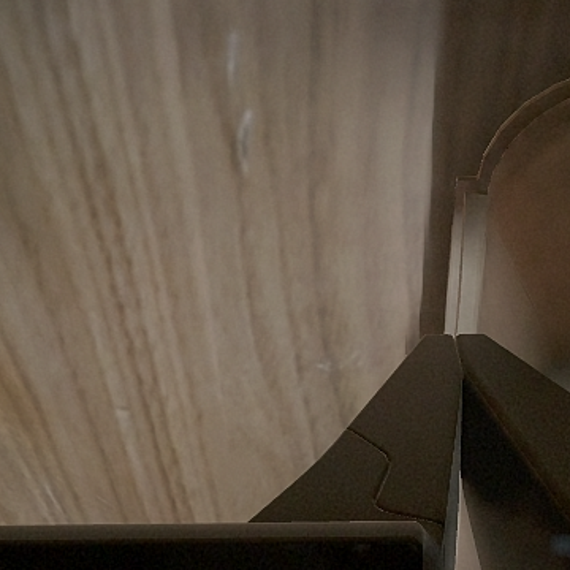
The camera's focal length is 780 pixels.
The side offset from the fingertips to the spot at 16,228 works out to 9 cm to the left.
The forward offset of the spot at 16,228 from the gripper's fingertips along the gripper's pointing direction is 7 cm.
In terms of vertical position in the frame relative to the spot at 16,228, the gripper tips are further down.
